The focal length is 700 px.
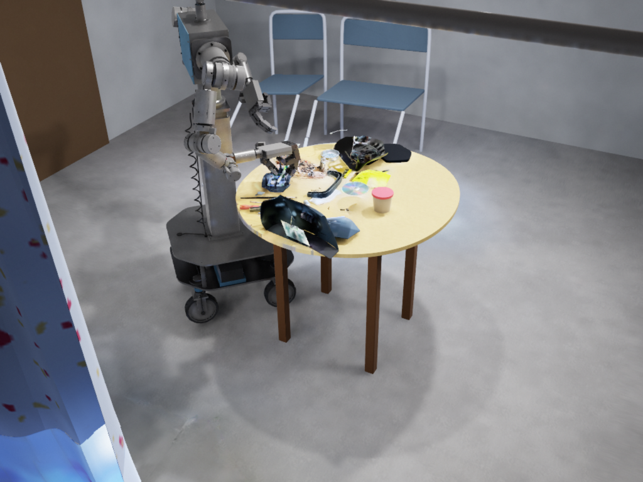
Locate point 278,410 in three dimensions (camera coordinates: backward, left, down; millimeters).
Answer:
(-3082, 190, 749)

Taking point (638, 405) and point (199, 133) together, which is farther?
point (638, 405)

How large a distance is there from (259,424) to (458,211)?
209.4cm

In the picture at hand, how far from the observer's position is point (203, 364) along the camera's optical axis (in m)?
3.332

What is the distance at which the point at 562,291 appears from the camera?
3768 millimetres

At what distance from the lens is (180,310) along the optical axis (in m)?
3.674

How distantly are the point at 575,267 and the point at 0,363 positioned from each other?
3.152 m

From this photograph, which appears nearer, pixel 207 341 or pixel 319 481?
pixel 319 481

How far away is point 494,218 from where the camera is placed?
4403mm

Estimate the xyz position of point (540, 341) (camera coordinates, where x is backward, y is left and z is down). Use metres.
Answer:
(-3.436, -1.079, 0.495)

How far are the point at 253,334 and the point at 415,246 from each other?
0.920 m

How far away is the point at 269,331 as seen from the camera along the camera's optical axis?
3527mm

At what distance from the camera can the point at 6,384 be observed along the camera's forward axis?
5.778ft

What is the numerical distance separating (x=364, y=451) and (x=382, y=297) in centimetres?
103.4

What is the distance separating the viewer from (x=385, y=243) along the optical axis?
2750 millimetres

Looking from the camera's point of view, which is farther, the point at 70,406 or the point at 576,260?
the point at 576,260

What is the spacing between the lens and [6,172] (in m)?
1.388
